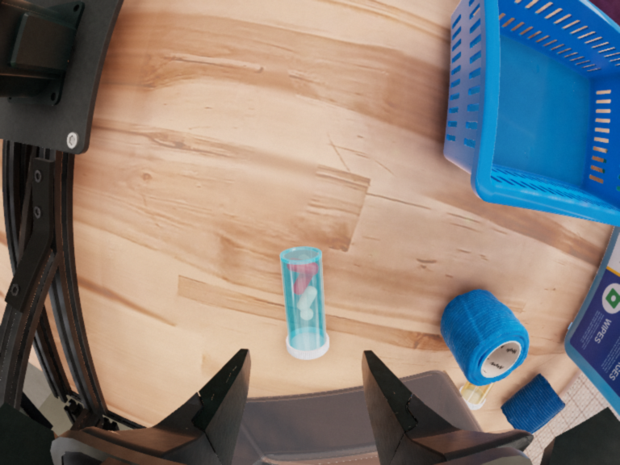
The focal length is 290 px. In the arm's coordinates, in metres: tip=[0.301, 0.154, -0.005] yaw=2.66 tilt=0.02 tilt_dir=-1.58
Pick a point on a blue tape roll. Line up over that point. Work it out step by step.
Blue tape roll: pixel (502, 342)
Where the gripper would land: (306, 317)
Error right in the image ≈ 0.109 m
Error up in the image ≈ -0.007 m
Image right, in the arm's axes = (cos(yaw), sin(yaw)) = (cos(2.66), sin(2.66)) = (-0.886, 0.463)
Image up, in the arm's axes = (-sin(yaw), cos(yaw)) = (-0.463, -0.886)
Move = error right · image right + error up · image up = 0.109 · (-0.886, 0.463) + (-0.007) · (-0.463, -0.886) = (-0.093, 0.057) m
Target = tip + move = (0.301, 0.154) + (-0.093, 0.057) = (0.208, 0.211) m
Distance to move = √((-0.093)² + 0.057²) = 0.109 m
Lined up before the move (within 0.02 m)? 0.109 ≥ 0.02, so no
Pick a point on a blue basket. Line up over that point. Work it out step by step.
Blue basket: pixel (540, 139)
Where the gripper would land: (306, 317)
Error right in the image ≈ 0.150 m
Error up in the image ≈ 0.104 m
Image right, in the arm's axes = (cos(yaw), sin(yaw)) = (cos(2.66), sin(2.66)) = (-0.886, 0.463)
Image up, in the arm's axes = (-sin(yaw), cos(yaw)) = (-0.463, -0.886)
Move = error right · image right + error up · image up = 0.150 · (-0.886, 0.463) + 0.104 · (-0.463, -0.886) = (-0.181, -0.023) m
Target = tip + move = (0.301, 0.154) + (-0.181, -0.023) = (0.120, 0.131) m
Distance to move = √((-0.181)² + (-0.023)²) = 0.182 m
Lined up before the move (within 0.02 m)? 0.182 ≥ 0.02, so no
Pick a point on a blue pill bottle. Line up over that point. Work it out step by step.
Blue pill bottle: pixel (305, 289)
Where the gripper would land: (306, 317)
Error right in the image ≈ 0.000 m
Error up in the image ≈ 0.018 m
Image right, in the arm's axes = (cos(yaw), sin(yaw)) = (cos(2.66), sin(2.66)) = (-0.886, 0.463)
Image up, in the arm's axes = (-sin(yaw), cos(yaw)) = (-0.463, -0.886)
Move = error right · image right + error up · image up = 0.000 · (-0.886, 0.463) + 0.018 · (-0.463, -0.886) = (-0.008, -0.016) m
Target = tip + move = (0.301, 0.154) + (-0.008, -0.016) = (0.293, 0.138) m
Distance to move = √((-0.008)² + (-0.016)²) = 0.018 m
Lined up before the move (within 0.02 m)? 0.018 < 0.02, so yes
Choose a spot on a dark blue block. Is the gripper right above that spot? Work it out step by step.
Dark blue block: pixel (525, 409)
Where the gripper would land: (306, 317)
Error right in the image ≈ 0.204 m
Error up in the image ≈ -0.124 m
Image right, in the arm's axes = (cos(yaw), sin(yaw)) = (cos(2.66), sin(2.66)) = (-0.886, 0.463)
Image up, in the arm's axes = (-sin(yaw), cos(yaw)) = (-0.463, -0.886)
Move = error right · image right + error up · image up = 0.204 · (-0.886, 0.463) + (-0.124) · (-0.463, -0.886) = (-0.123, 0.204) m
Target = tip + move = (0.301, 0.154) + (-0.123, 0.204) = (0.178, 0.358) m
Distance to move = √((-0.123)² + 0.204²) = 0.238 m
Lined up (within 0.02 m)? 0.238 ≥ 0.02, so no
